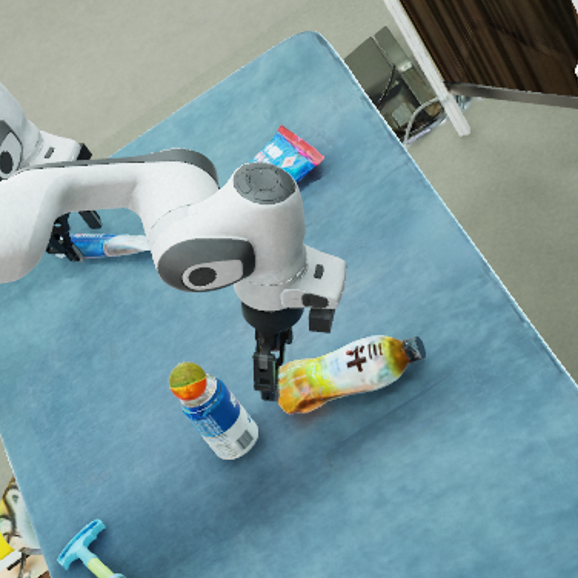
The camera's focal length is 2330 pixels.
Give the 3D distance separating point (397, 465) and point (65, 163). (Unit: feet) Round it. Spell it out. Two feet.
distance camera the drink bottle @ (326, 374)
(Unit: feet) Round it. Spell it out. Ten feet.
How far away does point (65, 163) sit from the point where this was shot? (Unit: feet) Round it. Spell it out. Nine feet.
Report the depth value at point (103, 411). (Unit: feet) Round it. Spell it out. Ten feet.
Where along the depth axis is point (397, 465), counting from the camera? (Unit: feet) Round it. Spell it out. Nine feet.
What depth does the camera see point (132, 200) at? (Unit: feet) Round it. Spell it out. Nine feet.
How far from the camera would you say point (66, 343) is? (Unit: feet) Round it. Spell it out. Eleven feet.
